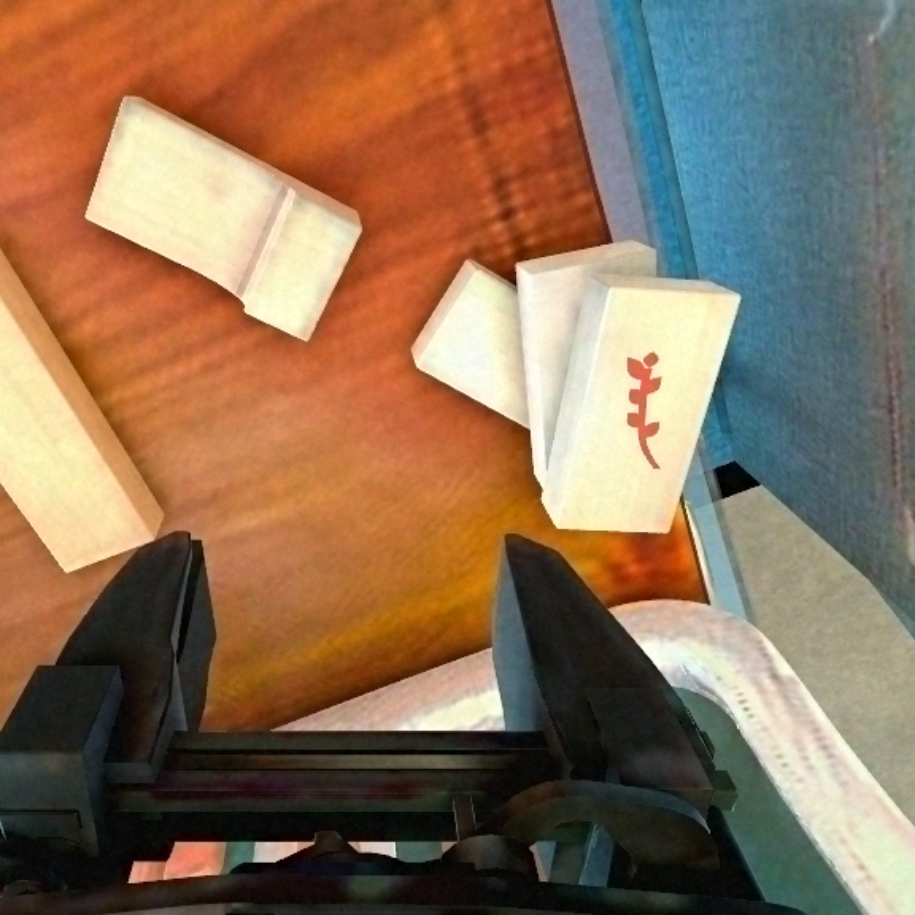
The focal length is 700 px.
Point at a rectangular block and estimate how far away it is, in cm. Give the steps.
Pixel: (606, 485)
Edge pixels: (613, 530), (666, 278)
Apparent size = sqrt((666 - 613)^2 + (530 - 278)^2) = 258 px
Actual size ≈ 6.1 cm
Depth = focal length * actual size / apparent size = 700 * 6.1 / 258 = 16.6 cm
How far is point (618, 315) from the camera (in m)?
0.153
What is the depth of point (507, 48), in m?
0.168
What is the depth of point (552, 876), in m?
0.097
